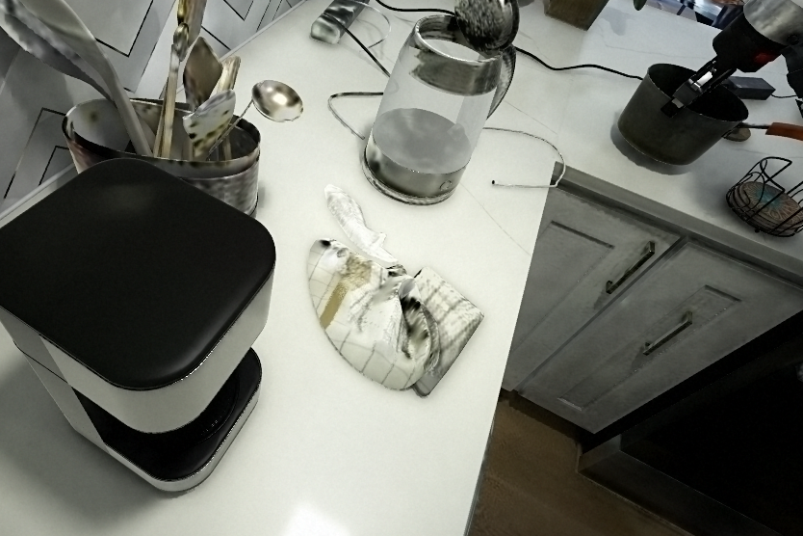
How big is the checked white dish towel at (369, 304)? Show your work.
Actual size ≈ 20.9 cm
Opposite edges: (337, 241), (411, 385)
Apparent size = √((411 − 337)² + (385 − 241)²) = 162 px
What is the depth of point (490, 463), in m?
1.390
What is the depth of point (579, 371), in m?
1.224
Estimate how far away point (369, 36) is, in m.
1.082
